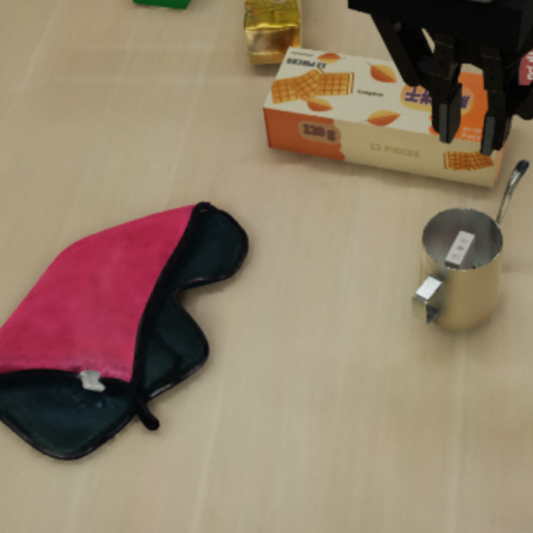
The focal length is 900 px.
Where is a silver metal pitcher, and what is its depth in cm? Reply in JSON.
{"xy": [449, 293], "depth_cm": 70.0}
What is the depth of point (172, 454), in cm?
68.7
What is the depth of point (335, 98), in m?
0.823
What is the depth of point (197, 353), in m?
0.729
